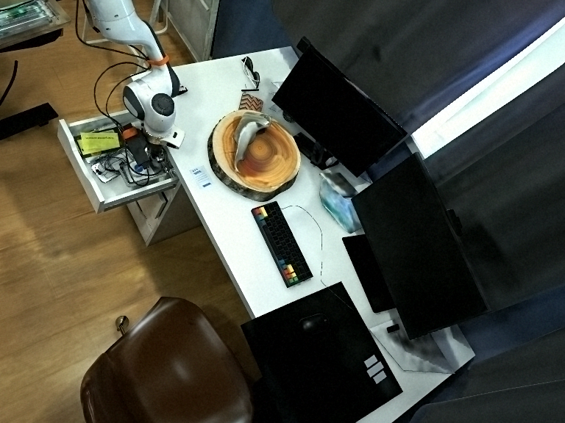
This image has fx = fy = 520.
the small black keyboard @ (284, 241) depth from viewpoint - 1.82 m.
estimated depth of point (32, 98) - 2.48 m.
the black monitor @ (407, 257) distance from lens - 1.77 m.
